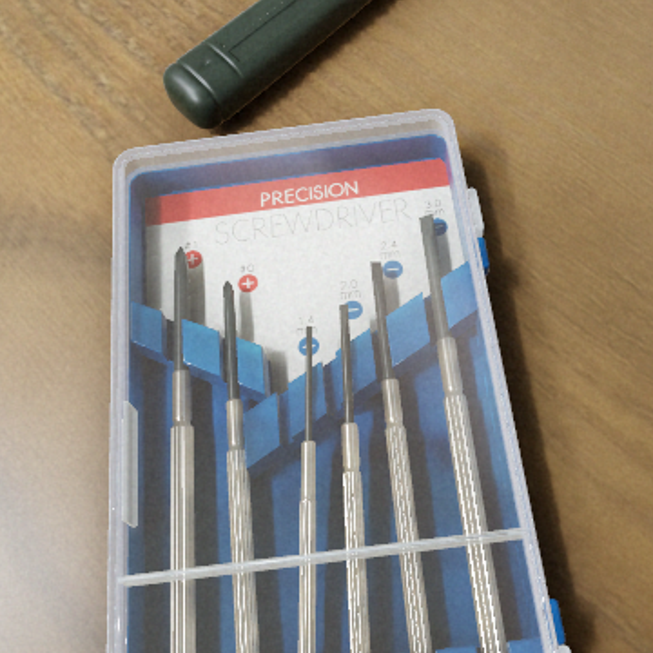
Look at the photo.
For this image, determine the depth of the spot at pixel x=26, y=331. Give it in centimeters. 18.8 cm
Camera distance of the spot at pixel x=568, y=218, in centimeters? 18.5 cm
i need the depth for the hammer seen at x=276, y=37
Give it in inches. 7.8 in
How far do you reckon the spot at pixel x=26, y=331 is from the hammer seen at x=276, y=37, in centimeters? 8.4 cm
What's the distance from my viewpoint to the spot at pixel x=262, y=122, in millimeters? 204 mm
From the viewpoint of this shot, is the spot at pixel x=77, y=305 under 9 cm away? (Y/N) N
